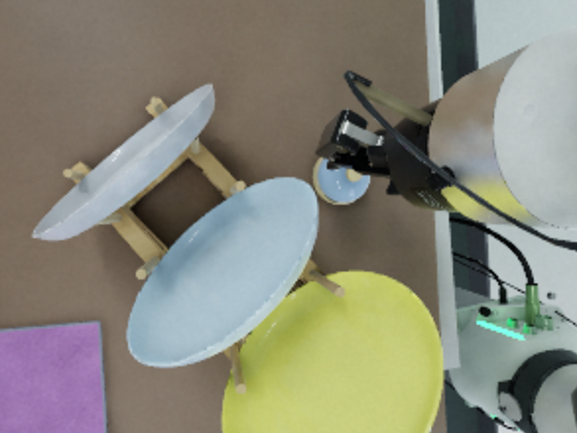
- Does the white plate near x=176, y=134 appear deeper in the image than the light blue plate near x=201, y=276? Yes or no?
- No
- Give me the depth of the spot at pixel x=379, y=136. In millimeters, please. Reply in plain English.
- Estimated at 274 mm.
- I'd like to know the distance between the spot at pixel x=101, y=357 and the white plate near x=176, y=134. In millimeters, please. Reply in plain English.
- That's roughly 289 mm.
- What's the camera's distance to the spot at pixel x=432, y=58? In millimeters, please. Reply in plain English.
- It's roughly 473 mm from the lens.
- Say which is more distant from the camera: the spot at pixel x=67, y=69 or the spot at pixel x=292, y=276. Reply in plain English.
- It would be the spot at pixel x=67, y=69.
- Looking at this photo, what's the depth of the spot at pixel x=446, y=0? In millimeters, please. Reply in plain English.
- Somewhere near 1311 mm.
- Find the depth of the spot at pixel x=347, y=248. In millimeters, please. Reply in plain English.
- I'd estimate 452 mm.
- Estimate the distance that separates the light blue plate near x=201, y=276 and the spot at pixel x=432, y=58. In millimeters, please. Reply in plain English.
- Roughly 395 mm in a straight line.
